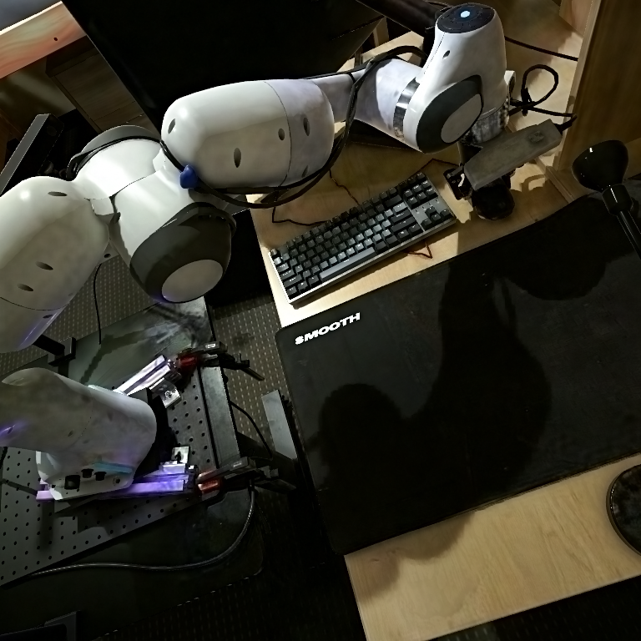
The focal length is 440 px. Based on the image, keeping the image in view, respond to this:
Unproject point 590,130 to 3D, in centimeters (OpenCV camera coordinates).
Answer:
(45.9, -32.3, 74.7)

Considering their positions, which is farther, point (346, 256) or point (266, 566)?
point (266, 566)

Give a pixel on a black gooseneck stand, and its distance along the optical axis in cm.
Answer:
(609, 166), 28.2 cm

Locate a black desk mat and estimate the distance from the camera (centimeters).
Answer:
(427,411), 70.1 centimeters

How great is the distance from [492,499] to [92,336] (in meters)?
0.896

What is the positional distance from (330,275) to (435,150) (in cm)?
30.9

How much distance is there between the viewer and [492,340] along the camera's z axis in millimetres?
723

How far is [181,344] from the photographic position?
93.8 cm

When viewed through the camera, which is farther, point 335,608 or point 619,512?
point 335,608

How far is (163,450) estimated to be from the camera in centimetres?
82.4

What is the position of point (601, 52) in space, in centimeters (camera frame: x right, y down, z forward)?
(39.8, -38.0, 62.2)

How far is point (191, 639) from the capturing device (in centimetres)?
135.2

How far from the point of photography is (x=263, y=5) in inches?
28.38

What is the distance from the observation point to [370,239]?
33.27 inches

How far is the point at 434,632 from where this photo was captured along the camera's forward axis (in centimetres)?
57.7

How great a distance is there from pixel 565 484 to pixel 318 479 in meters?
0.356

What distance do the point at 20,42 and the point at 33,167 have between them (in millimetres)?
1245

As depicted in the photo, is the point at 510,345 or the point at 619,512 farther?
the point at 510,345

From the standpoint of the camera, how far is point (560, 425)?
0.640 m
